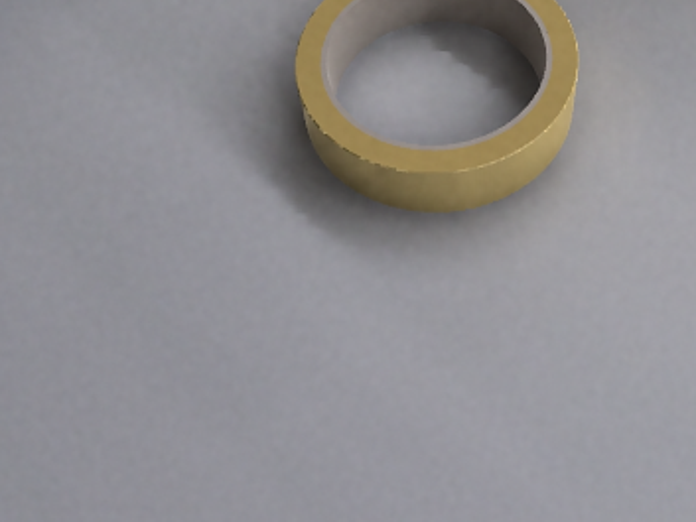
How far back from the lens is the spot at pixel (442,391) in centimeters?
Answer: 31.3 cm
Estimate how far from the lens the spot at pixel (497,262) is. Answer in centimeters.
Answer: 33.3 cm
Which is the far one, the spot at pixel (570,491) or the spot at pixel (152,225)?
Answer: the spot at pixel (152,225)
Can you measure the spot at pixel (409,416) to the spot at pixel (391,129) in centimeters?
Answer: 11.1 cm
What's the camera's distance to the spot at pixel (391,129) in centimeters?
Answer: 36.6 cm
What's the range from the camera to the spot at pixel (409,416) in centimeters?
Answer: 31.0 cm
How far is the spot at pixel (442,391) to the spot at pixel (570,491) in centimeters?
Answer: 5.0 cm
